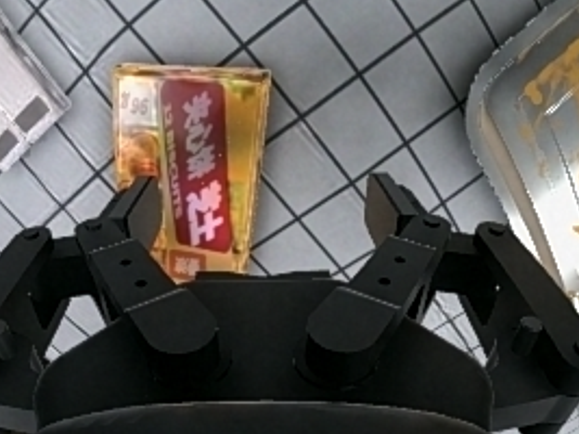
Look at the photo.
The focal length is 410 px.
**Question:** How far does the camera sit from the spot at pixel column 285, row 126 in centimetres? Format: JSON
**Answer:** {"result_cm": 21.4}

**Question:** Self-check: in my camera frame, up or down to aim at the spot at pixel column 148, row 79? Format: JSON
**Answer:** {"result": "up"}

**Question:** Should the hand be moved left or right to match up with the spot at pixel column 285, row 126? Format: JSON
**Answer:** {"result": "right"}

